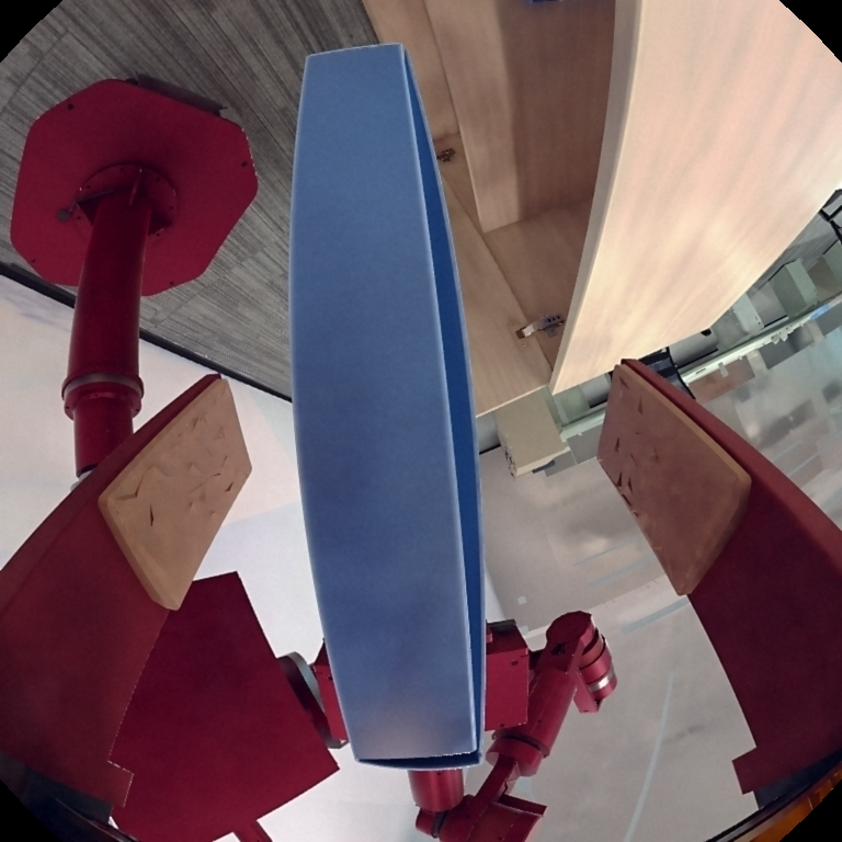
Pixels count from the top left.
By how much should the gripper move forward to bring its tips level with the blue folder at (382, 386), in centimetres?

Around 1.3 centimetres to go.

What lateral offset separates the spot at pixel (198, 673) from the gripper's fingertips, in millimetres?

Roughly 251 millimetres to the left.

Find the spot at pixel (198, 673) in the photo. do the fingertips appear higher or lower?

In the photo, the fingertips appear higher than the spot at pixel (198, 673).

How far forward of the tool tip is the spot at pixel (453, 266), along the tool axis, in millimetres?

30 millimetres forward.

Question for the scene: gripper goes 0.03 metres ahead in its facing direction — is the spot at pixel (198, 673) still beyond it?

Yes

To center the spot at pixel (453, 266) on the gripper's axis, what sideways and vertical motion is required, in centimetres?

The sideways and vertical offset from the gripper's axis to the spot at pixel (453, 266) is 0.8 centimetres to the right and 2.6 centimetres up.

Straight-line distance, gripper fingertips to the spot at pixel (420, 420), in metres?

The fingertips are 0.011 metres from the spot at pixel (420, 420).

